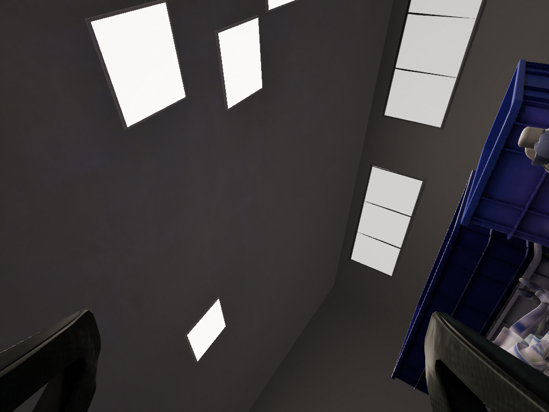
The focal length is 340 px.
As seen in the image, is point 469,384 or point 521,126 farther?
point 521,126

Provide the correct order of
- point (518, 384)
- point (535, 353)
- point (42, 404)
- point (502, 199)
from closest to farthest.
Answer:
point (518, 384)
point (42, 404)
point (535, 353)
point (502, 199)

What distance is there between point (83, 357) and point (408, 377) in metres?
2.01

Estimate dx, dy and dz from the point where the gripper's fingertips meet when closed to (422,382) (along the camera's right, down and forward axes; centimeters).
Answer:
(75.0, 85.0, 161.7)

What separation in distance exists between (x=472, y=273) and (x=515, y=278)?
0.445 ft

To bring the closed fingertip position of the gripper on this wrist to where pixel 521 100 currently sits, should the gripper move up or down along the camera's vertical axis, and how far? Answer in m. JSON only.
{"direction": "up", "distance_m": 0.279}

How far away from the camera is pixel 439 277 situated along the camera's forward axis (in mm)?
1392

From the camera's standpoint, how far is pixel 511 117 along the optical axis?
781mm

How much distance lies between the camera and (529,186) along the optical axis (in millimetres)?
839

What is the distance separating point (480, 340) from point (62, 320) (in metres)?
0.10

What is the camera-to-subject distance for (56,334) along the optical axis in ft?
0.26

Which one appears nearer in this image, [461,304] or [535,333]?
[535,333]

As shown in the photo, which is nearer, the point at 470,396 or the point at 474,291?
the point at 470,396

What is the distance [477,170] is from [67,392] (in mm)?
1393

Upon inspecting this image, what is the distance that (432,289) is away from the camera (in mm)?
1422

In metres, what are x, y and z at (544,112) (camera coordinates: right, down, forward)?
(0.606, -0.208, 0.763)

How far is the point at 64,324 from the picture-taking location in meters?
0.09

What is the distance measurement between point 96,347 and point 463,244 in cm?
140.4

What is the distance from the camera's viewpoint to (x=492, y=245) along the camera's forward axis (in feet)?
4.01

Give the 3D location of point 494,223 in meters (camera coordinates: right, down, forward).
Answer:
(0.591, 0.048, 0.915)

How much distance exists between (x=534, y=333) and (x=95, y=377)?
129.4 cm

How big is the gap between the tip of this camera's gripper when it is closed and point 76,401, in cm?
4.8

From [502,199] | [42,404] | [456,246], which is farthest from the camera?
[456,246]

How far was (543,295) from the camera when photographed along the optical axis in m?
0.89

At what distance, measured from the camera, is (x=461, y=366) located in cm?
7.8

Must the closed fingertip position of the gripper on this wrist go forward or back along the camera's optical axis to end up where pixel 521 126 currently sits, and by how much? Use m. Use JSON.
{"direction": "forward", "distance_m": 0.694}

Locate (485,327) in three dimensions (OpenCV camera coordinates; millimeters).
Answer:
(859, 494, 1386)
